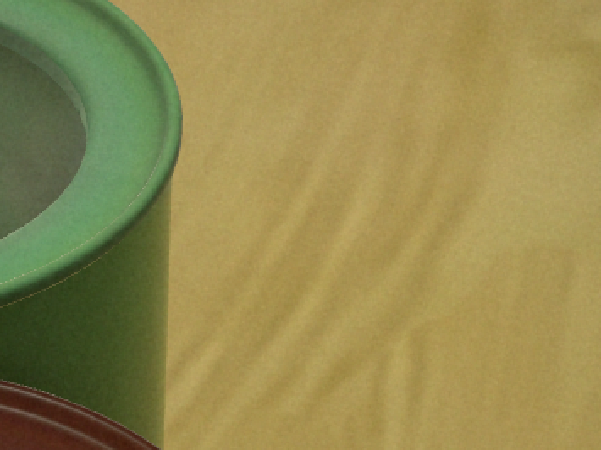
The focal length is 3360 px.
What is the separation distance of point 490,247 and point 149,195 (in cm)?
24.2

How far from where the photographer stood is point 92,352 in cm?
47.8

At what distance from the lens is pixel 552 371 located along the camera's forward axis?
0.676 meters

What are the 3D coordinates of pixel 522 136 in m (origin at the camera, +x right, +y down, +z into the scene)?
(0.049, -0.020, 0.745)

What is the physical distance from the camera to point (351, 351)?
0.678 metres

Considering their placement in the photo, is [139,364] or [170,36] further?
[170,36]

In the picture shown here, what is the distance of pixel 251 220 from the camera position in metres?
0.714

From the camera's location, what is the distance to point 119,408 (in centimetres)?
49.2

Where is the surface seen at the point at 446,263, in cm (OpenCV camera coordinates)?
(3.0, 0.8, 70.4)

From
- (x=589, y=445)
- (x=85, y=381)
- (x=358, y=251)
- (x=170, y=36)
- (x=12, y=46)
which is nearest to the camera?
(x=85, y=381)

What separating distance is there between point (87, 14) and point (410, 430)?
0.167 meters

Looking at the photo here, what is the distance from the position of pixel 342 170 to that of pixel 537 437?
97 millimetres

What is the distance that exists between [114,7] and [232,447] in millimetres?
157

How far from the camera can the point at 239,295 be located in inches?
27.24

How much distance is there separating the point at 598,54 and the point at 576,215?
0.213 feet

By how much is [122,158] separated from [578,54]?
0.300m

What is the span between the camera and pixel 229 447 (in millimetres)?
652

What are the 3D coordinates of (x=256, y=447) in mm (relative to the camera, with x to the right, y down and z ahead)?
(-9, 43, 652)

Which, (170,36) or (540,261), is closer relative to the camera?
(540,261)

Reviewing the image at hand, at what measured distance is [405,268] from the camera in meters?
0.702

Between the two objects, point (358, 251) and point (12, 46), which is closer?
point (12, 46)

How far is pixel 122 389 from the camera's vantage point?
1.610 feet

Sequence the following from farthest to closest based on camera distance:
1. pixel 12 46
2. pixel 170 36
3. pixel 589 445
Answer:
pixel 170 36, pixel 589 445, pixel 12 46
